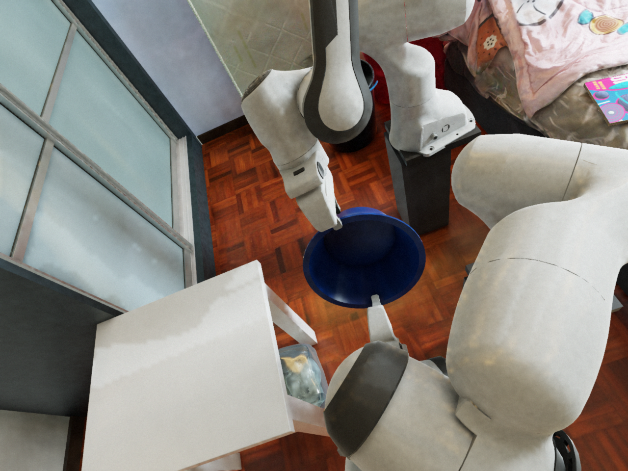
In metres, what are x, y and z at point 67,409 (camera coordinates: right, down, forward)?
(-0.846, 0.599, 1.212)

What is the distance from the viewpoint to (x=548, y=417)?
23.3 cm

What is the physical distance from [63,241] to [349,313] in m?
0.85

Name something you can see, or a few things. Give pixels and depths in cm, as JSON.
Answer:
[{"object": "side table", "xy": [194, 392], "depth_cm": 67.0}, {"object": "basin", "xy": [379, 241], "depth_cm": 86.6}]

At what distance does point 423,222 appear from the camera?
4.021 ft

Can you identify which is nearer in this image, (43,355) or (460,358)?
(460,358)

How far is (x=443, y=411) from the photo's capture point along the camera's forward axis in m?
0.28

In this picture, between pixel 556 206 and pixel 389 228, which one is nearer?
pixel 556 206

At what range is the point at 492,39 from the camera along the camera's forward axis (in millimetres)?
1102

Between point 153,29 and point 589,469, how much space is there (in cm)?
204.7

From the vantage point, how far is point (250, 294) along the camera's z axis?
0.74 m

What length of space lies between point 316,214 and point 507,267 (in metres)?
0.34

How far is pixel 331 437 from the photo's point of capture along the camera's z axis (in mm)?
307

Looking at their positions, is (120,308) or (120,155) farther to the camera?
(120,155)

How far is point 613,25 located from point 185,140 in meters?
1.72

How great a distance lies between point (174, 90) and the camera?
170.0cm

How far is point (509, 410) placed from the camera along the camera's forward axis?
0.792ft

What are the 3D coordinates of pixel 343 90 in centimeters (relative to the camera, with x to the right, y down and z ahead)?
(3.9, -19.4, 47.2)
